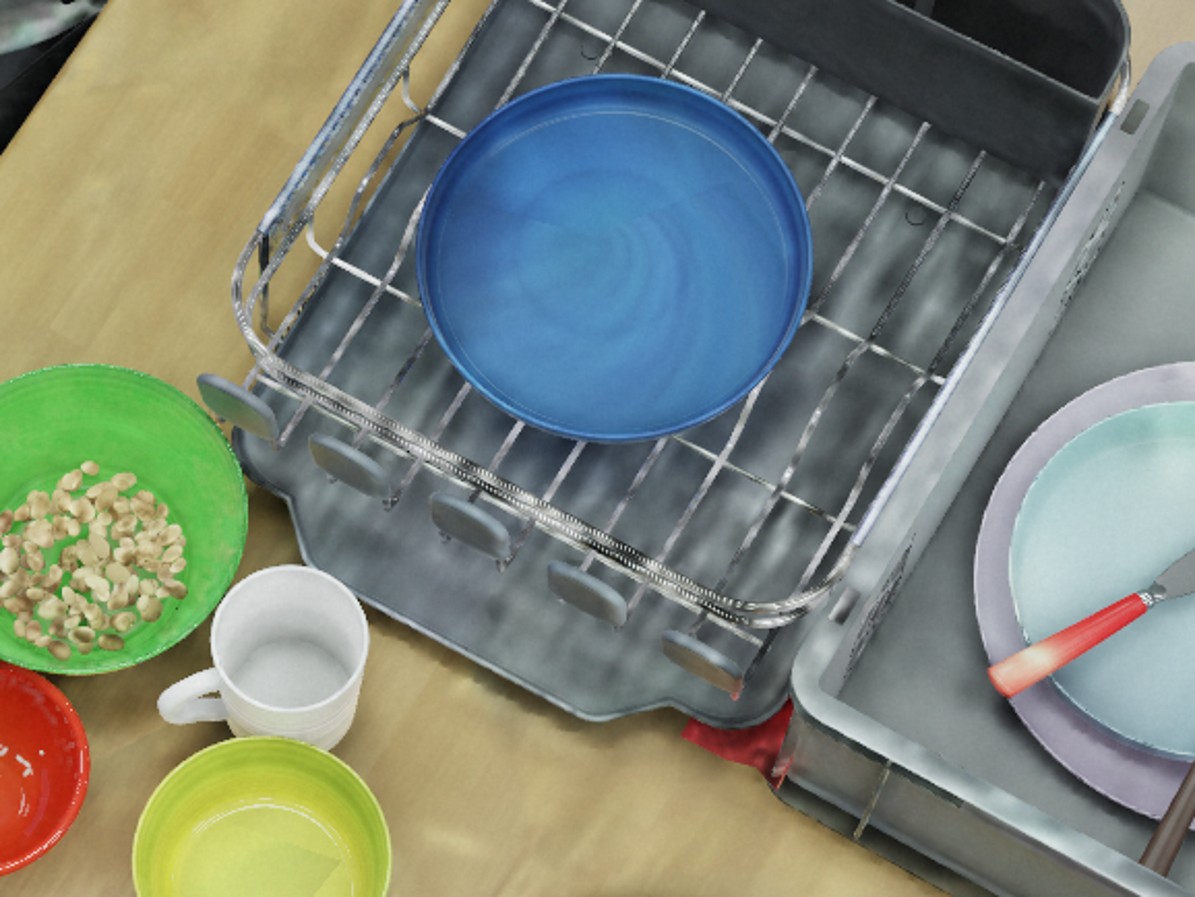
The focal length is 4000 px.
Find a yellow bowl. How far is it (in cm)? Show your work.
Position in the image: (315, 864)
Endpoints: (132, 860), (392, 860)
Size in the image = 392 − 132 = 260 px
Physical size ≈ 12.0 cm
Distance from the camera = focal length × physical size / size in the image = 4000 × 12.0 / 260 = 184.6 cm
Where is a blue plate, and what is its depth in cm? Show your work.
Position in the image: (563, 232)
Endpoints: (478, 392), (749, 122)
Size in the image = √((749 − 478)² + (392 − 122)²) = 383 px
Physical size ≈ 18.5 cm
Distance from the camera = focal length × physical size / size in the image = 4000 × 18.5 / 383 = 193.2 cm
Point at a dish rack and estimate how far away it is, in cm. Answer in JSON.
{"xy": [331, 153], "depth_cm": 192.8}
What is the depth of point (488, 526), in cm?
180.5
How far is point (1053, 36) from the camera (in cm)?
192.5
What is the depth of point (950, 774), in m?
1.770
